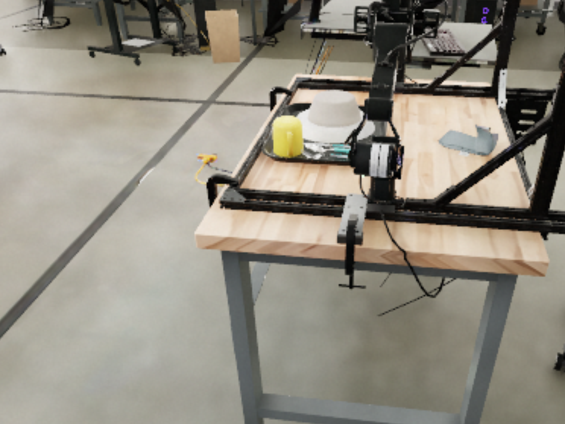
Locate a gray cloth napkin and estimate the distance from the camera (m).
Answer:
[476, 143], 1.515 m

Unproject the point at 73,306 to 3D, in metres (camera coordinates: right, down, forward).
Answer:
(-0.879, 0.405, 2.352)

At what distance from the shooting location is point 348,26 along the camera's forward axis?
2.324 metres

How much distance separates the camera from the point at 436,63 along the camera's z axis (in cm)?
230.9

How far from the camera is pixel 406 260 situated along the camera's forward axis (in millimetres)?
1122

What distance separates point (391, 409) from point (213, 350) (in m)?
0.826

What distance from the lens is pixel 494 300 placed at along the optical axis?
115.4 centimetres

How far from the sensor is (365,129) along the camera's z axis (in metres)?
1.652

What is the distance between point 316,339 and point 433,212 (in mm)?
1000

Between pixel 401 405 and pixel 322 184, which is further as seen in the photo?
pixel 401 405

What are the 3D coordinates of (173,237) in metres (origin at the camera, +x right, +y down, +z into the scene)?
(-0.542, 0.137, 2.792)

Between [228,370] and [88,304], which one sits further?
[88,304]

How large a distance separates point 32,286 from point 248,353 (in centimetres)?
149.0

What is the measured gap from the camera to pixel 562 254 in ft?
8.223

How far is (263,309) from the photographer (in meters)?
2.267

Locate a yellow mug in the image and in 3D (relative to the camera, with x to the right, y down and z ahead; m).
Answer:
[283, 129], at (0.006, -0.220, 1.512)

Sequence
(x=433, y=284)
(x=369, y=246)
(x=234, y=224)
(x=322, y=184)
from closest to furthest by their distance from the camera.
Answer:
(x=369, y=246) → (x=234, y=224) → (x=322, y=184) → (x=433, y=284)

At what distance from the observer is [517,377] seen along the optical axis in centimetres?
185.1

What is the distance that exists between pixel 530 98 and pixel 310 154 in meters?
0.918

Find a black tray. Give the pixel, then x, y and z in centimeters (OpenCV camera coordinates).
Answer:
(327,160), at (12.3, -13.6, 147.0)

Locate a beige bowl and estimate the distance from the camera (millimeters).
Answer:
(347, 108), 1643 millimeters
